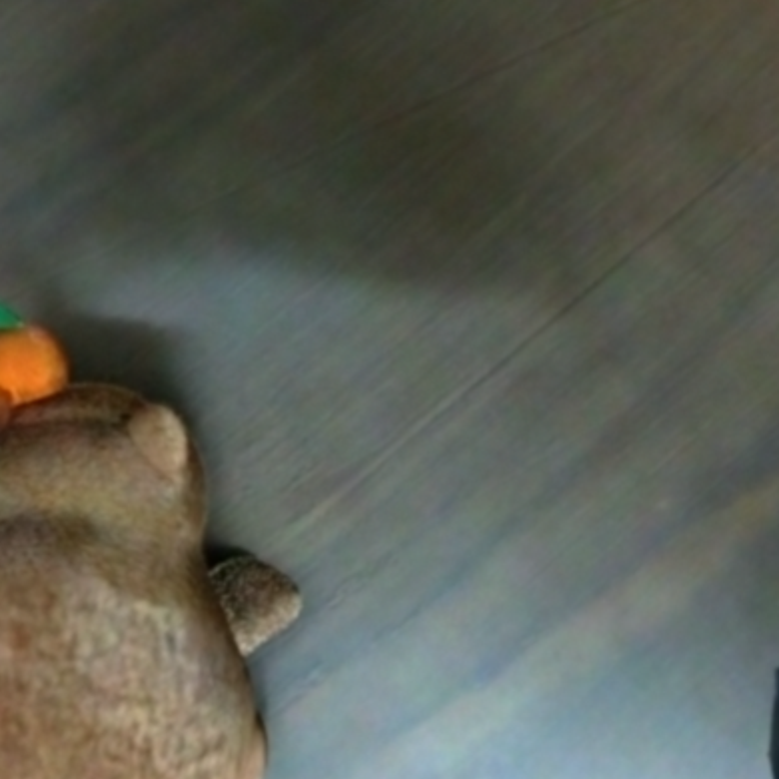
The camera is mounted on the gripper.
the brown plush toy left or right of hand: left
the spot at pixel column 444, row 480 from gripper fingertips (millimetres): 131
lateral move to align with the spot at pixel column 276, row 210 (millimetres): left 33
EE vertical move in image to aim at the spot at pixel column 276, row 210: up
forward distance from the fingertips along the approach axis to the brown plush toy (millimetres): 52
